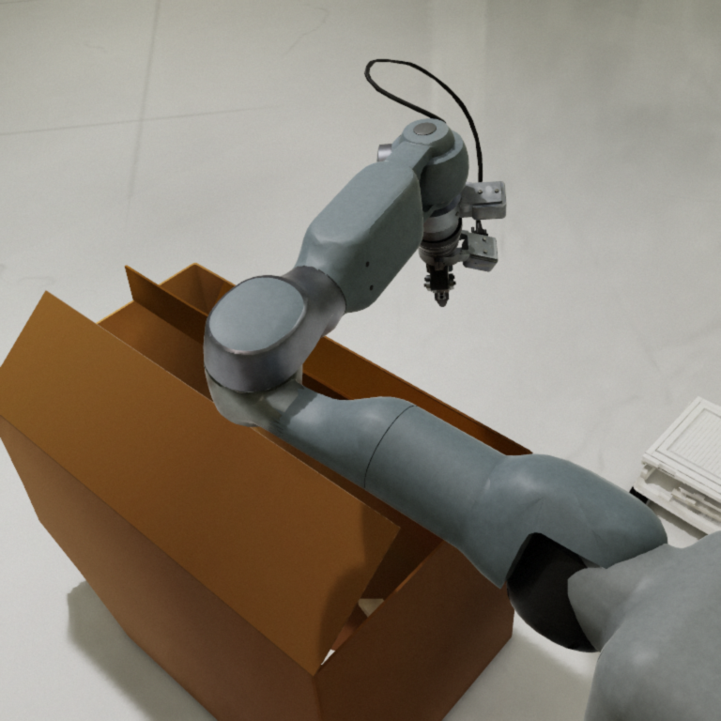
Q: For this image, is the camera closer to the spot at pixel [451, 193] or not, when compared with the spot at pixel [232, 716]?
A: Yes
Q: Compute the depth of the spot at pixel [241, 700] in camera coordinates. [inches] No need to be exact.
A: 49 inches
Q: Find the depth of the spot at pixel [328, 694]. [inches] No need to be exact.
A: 40 inches
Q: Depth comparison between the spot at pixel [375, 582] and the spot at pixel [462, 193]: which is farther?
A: The spot at pixel [375, 582]
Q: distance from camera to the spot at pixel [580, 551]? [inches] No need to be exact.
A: 27 inches
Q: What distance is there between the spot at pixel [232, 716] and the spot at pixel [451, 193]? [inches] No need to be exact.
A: 33 inches
